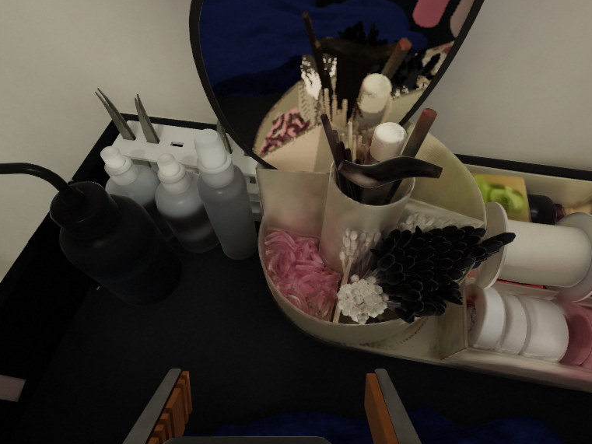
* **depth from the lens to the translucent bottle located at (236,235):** 0.27 m
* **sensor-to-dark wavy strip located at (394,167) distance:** 0.16 m
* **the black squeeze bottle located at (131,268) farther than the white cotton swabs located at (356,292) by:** 0.04 m
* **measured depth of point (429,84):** 0.18 m
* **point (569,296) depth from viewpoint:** 0.22 m
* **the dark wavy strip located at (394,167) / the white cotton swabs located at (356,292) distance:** 0.07 m
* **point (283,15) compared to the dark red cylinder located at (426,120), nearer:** point (283,15)
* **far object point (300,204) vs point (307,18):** point (300,204)
